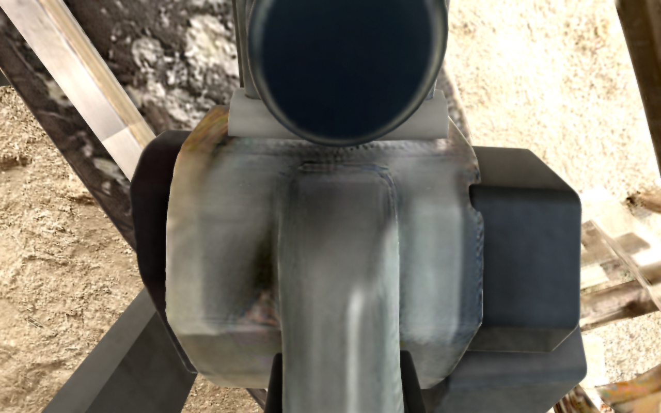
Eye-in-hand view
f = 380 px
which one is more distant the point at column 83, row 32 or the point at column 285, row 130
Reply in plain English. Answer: The point at column 83, row 32, by depth.
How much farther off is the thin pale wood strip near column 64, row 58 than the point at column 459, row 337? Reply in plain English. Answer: I'd say 11.1 cm.
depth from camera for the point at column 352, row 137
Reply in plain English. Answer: It's about 8.3 cm away.
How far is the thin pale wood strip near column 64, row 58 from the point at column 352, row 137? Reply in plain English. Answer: ~24.1 cm
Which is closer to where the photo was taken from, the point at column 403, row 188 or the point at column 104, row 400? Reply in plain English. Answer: I'd say the point at column 403, row 188.
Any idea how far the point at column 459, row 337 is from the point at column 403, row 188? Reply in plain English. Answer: About 5.2 cm apart.
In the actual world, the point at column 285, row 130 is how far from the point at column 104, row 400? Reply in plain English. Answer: About 53.5 cm.
